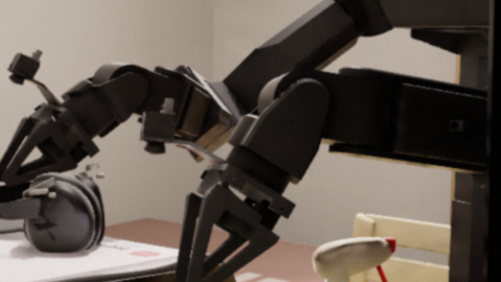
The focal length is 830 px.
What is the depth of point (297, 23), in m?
1.363
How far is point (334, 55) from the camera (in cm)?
138.3
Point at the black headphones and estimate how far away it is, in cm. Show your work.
Pixel: (58, 205)
Edge pixels: (36, 177), (52, 252)
Apparent span = √((52 - 36)² + (252 - 177)²) = 77 px
Actual span ≈ 8.2 cm
Distance = focal length · actual span / apparent span = 830 · 8.2 / 77 = 88.4 cm
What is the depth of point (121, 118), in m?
1.016
